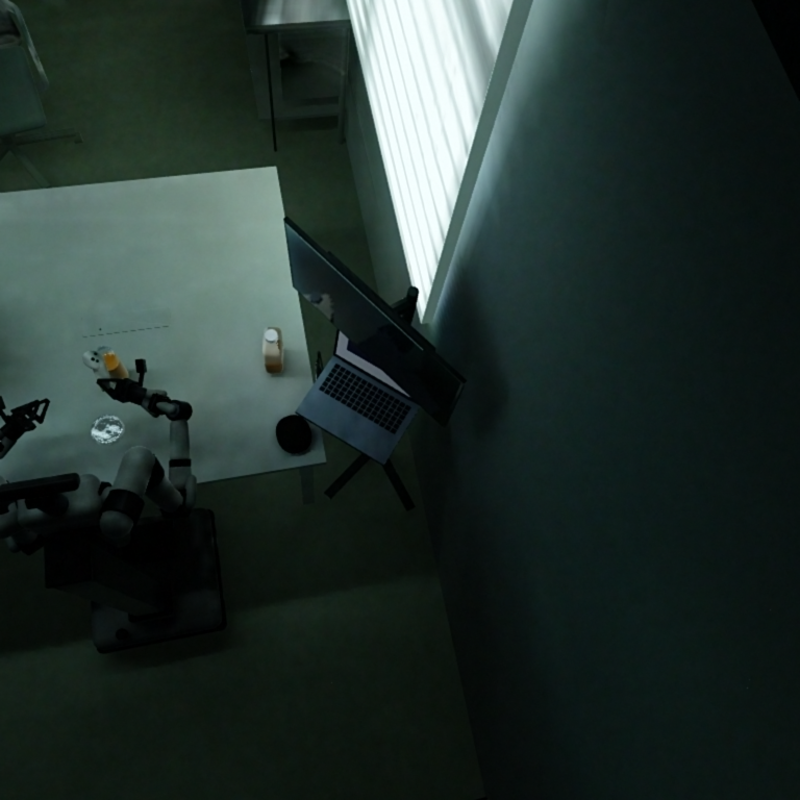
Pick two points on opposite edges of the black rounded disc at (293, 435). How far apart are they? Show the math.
Real span ≈ 13.3 cm
Edge pixels: (293, 414), (293, 453)
Span in pixels = 453 - 414 = 39 px
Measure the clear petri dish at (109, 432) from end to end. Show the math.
Real span ≈ 10.7 cm
Edge pixels: (90, 430), (124, 430)
Span in pixels = 124 - 90 = 34 px
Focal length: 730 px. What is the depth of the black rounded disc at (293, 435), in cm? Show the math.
Depth = focal length × real span / span in pixels = 730 × 13.3 / 39 = 248.9 cm
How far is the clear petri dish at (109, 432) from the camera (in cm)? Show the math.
Depth = focal length × real span / span in pixels = 730 × 10.7 / 34 = 229.7 cm
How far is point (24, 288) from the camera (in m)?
2.57
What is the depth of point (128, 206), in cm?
273.1
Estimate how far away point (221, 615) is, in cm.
283.2
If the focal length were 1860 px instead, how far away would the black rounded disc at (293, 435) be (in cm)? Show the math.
Depth = focal length × real span / span in pixels = 1860 × 13.3 / 39 = 634.3 cm
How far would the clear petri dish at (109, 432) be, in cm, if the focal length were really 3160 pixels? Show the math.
Depth = focal length × real span / span in pixels = 3160 × 10.7 / 34 = 994.5 cm
